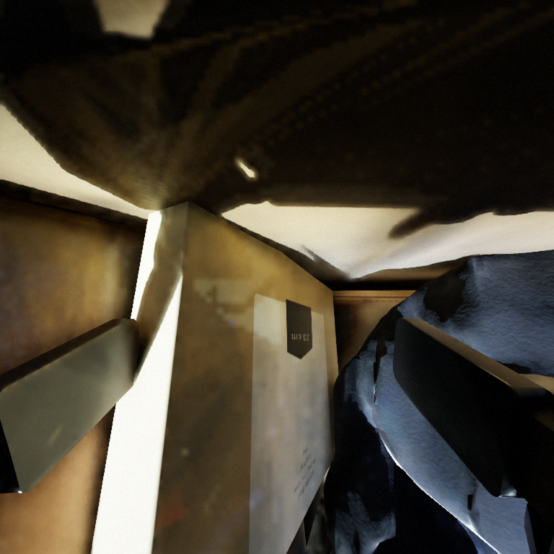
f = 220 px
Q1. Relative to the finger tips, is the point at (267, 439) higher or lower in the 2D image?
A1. Lower

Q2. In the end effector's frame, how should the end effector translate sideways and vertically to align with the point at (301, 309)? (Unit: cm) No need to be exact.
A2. 2 centimetres to the right; 2 centimetres down

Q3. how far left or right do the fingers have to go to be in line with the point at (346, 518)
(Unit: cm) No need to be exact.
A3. 5 centimetres to the right

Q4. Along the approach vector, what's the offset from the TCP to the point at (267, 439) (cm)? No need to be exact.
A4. Around 1 centimetre

